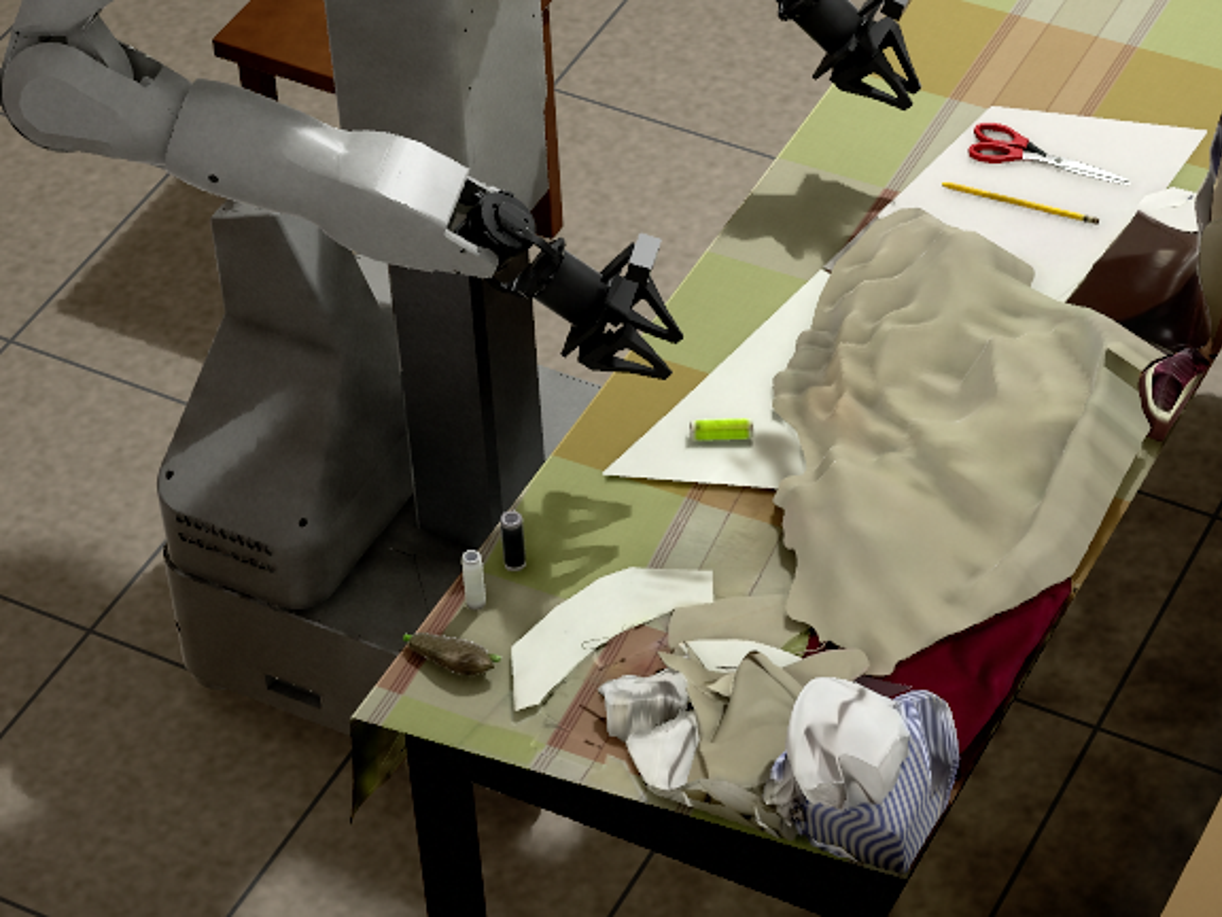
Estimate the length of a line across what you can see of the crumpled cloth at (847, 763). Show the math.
Physical size ≈ 11.3 cm
Endpoints: (785, 740), (897, 781)
Size in pixels = √((897 − 785)² + (781 − 740)²) = 119 px
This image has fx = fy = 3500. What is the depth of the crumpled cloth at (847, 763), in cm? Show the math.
Distance from the camera = focal length × physical size / size in pixels = 3500 × 11.3 / 119 = 332.4 cm
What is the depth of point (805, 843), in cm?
320.3
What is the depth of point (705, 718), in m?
3.273
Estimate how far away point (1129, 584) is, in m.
4.447
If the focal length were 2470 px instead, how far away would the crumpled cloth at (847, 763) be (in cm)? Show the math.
Distance from the camera = focal length × physical size / size in pixels = 2470 × 11.3 / 119 = 234.5 cm
